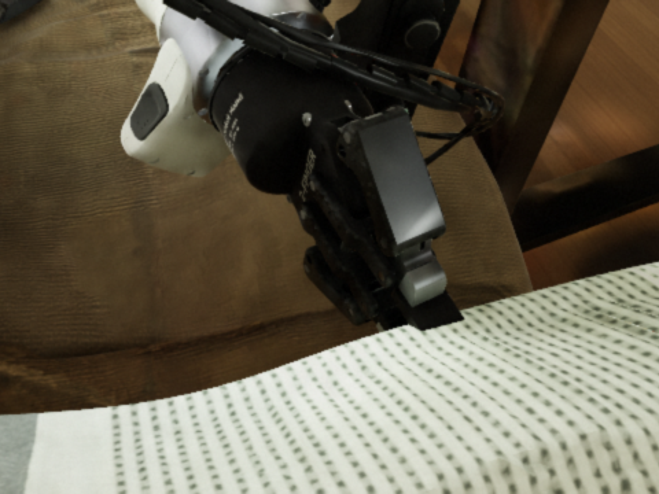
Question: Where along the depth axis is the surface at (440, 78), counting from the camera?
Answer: Approximately 144.9 cm.

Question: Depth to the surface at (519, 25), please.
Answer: It's 66.7 cm away.

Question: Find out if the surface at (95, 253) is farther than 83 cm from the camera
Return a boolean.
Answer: False

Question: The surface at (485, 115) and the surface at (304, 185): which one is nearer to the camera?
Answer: It's the surface at (304, 185).

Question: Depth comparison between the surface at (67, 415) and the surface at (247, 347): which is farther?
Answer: The surface at (247, 347) is further away.

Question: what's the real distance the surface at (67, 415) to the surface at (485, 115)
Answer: ~30.5 cm

